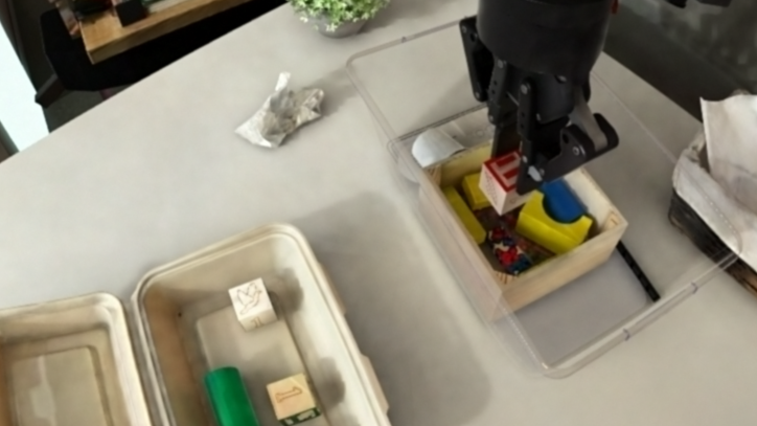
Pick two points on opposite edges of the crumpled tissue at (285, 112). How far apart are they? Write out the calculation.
Actual size ≈ 7.7 cm
Edges: (259, 145), (304, 90)
Size in pixels = √((304 - 259)² + (145 - 90)²) = 71 px
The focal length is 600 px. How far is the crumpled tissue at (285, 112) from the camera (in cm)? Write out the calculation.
Depth = focal length · actual size / size in pixels = 600 · 7.7 / 71 = 65.1 cm
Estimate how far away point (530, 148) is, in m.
0.354
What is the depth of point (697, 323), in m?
0.448
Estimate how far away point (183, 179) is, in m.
0.609
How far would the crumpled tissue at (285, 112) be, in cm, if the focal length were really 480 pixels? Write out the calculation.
Depth = focal length · actual size / size in pixels = 480 · 7.7 / 71 = 52.1 cm
